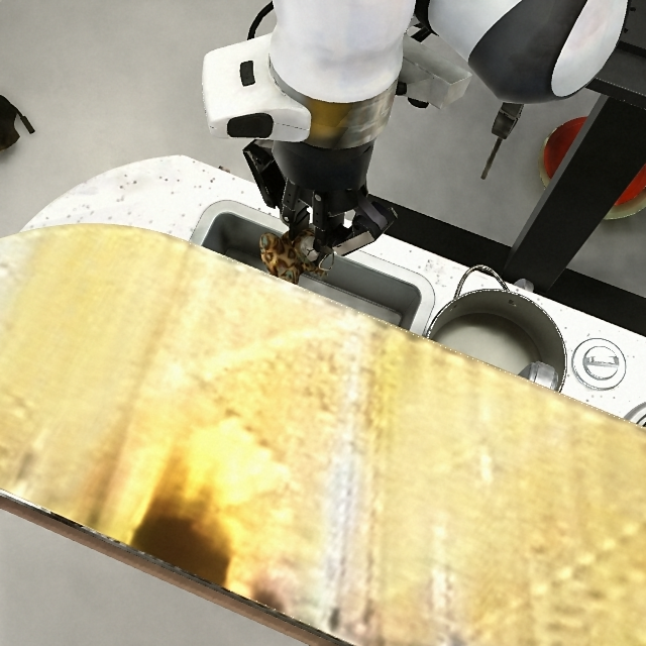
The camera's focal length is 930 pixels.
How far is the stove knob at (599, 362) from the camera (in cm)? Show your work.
True span ≈ 3.5 cm
Edge pixels: (587, 350), (613, 376)
Span in pixels = √((613 − 587)² + (376 − 350)²) = 37 px
Distance from the camera = focal length × true span ÷ span in pixels = 930 × 3.5 ÷ 37 = 88.0 cm
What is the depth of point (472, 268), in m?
0.860
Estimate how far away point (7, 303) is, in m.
0.477
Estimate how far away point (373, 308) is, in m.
0.997
